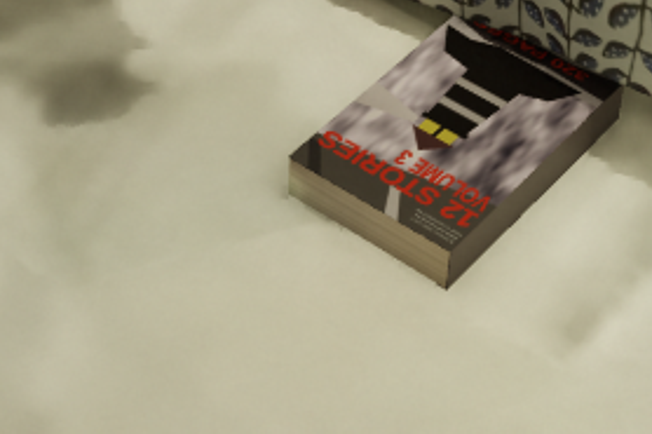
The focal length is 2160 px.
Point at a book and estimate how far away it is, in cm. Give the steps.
Location: (437, 167)
Opposite edges: (387, 70), (527, 210)
Apparent size = sqrt((527 - 387)^2 + (210 - 70)^2) = 198 px
Actual size ≈ 10.9 cm
Distance from the camera = focal length * actual size / apparent size = 2160 * 10.9 / 198 = 118.9 cm
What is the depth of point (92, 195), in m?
1.114
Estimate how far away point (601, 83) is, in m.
1.177
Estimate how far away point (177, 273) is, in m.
1.077
